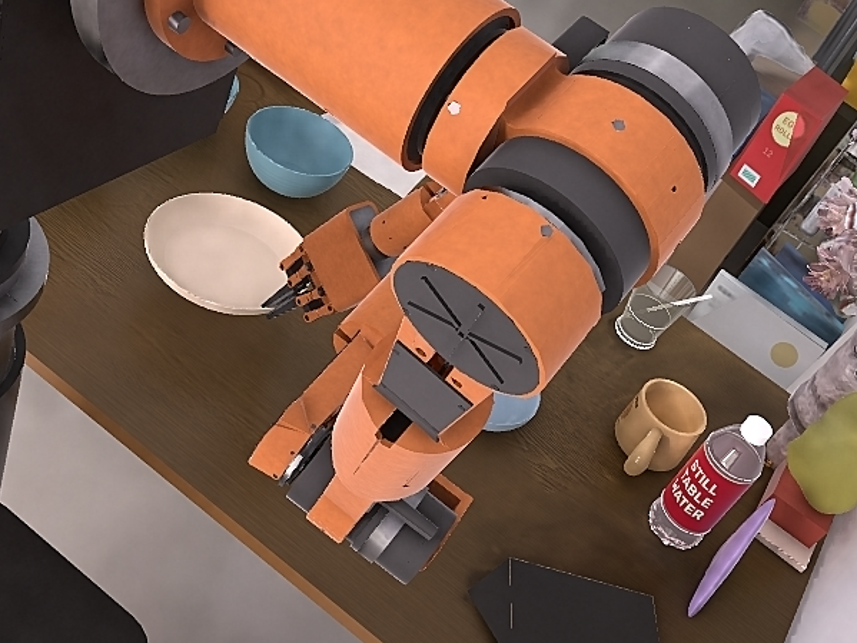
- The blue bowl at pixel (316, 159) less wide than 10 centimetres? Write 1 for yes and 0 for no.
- 0
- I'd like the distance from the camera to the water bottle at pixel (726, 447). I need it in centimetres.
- roughly 119 centimetres
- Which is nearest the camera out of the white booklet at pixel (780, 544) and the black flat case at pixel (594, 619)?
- the black flat case
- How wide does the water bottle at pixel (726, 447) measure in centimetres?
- roughly 7 centimetres
